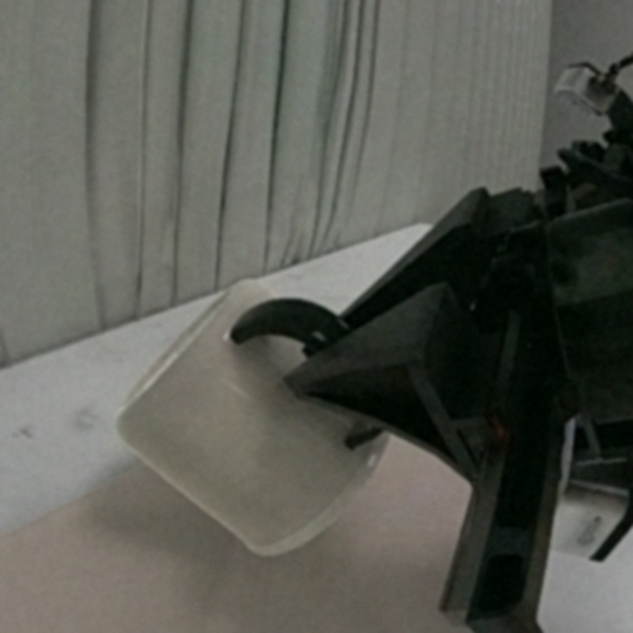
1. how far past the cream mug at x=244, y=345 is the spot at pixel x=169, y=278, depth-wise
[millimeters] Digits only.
397
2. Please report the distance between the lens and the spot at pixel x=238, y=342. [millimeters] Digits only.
193
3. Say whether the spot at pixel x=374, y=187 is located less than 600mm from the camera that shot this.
no
